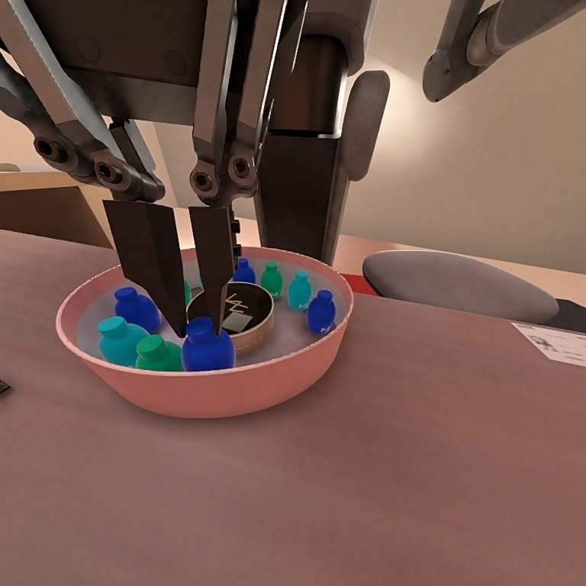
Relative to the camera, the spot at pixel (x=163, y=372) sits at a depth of 8 cm.
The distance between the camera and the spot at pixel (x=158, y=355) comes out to 10 cm.
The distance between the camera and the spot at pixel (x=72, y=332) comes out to 11 cm.
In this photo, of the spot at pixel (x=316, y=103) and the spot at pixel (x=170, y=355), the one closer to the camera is the spot at pixel (x=170, y=355).
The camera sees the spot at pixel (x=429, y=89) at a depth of 42 cm.
